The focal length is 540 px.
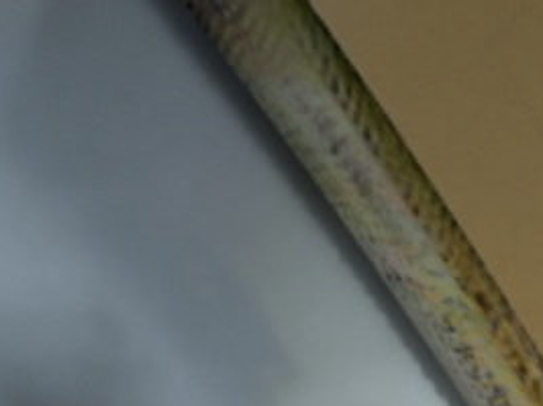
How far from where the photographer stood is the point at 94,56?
4.88 inches

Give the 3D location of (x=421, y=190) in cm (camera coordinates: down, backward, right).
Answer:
(-0.2, -11.0, 2.5)

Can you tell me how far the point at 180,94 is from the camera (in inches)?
5.14

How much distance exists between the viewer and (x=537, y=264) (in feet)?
0.379

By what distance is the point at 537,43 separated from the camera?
0.113 meters

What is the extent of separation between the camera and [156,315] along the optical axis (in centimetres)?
12.9

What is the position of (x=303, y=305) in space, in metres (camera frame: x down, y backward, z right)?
(0.026, -0.140, 0.006)

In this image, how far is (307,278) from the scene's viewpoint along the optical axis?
141 millimetres

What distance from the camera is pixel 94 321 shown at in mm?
124

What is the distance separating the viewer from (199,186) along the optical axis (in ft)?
0.433

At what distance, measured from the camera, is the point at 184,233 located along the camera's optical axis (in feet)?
0.429
